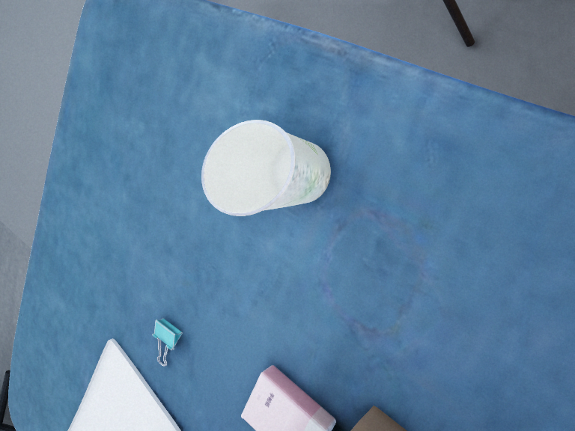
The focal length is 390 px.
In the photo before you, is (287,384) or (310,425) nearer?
(310,425)

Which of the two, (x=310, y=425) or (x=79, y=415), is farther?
(x=79, y=415)

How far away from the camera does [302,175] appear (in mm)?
272

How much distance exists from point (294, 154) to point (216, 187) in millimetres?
78

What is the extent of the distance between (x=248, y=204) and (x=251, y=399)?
0.182 meters

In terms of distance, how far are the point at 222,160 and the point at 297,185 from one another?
0.066 m

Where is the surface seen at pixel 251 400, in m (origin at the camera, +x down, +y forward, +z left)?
(0.167, 0.354, 0.032)

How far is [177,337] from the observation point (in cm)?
42.5

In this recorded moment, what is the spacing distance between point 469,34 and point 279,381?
895 millimetres

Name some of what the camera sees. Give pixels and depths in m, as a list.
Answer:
- white paper cup (259,173): 0.334 m
- teal binder clip (162,324): 0.424 m

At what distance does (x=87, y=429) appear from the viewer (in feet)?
1.723

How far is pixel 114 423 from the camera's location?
19.46 inches

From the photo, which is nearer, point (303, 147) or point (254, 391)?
point (303, 147)

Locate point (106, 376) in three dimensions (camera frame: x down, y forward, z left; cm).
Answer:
(20.4, 49.9, 23.0)

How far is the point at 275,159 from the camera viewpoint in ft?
1.132

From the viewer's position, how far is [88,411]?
524 millimetres

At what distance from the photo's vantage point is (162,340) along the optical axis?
1.408 ft

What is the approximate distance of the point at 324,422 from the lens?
32.5cm
